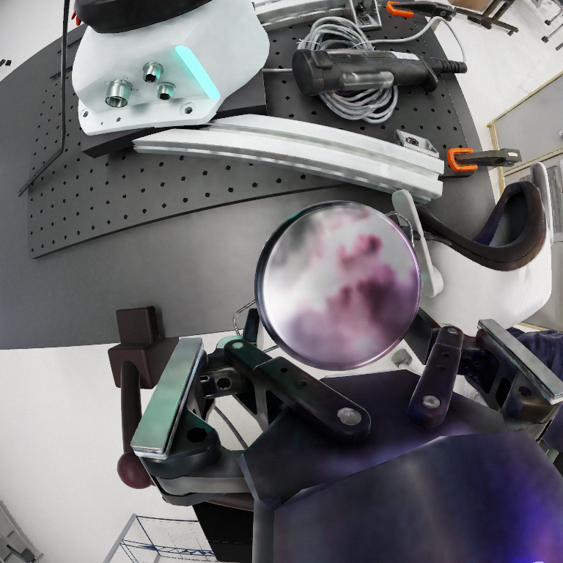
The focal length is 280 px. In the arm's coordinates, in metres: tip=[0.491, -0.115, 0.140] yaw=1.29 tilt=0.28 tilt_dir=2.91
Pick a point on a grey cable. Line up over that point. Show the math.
Grey cable: pixel (357, 113)
Spot straight below the gripper: (313, 293)
Gap right in the image: about 0.055 m
Gap up in the image: about 0.190 m
Image right, in the arm's axes = (cos(yaw), sin(yaw)) = (cos(1.29), sin(1.29)) = (0.277, 0.961)
Image up, in the arm's axes = (-sin(yaw), cos(yaw)) = (-0.961, 0.277)
Move = gap right * image right + gap up * image up = 0.055 * (0.277, 0.961) + 0.190 * (-0.961, 0.277) = (-0.167, 0.105) m
New position = tip + move = (0.491, -0.115) + (-0.167, 0.105) = (0.324, -0.010) m
Distance to move = sqrt((-0.167)^2 + 0.105^2) = 0.197 m
Already lined up (within 0.02 m)? 0.197 >= 0.02, so no
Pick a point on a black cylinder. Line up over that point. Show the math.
Black cylinder: pixel (324, 67)
Spot straight below the gripper: (313, 293)
Gap right in the image: about 0.016 m
Gap up in the image: about 0.214 m
Image right, in the arm's axes = (cos(yaw), sin(yaw)) = (cos(1.29), sin(1.29)) = (0.277, 0.961)
Image up, in the arm's axes = (-sin(yaw), cos(yaw)) = (-0.961, 0.277)
Move = gap right * image right + gap up * image up = 0.016 * (0.277, 0.961) + 0.214 * (-0.961, 0.277) = (-0.201, 0.075) m
New position = tip + move = (0.491, -0.115) + (-0.201, 0.075) = (0.290, -0.040) m
Distance to move = sqrt((-0.201)^2 + 0.075^2) = 0.215 m
Already lined up (within 0.02 m)? 0.215 >= 0.02, so no
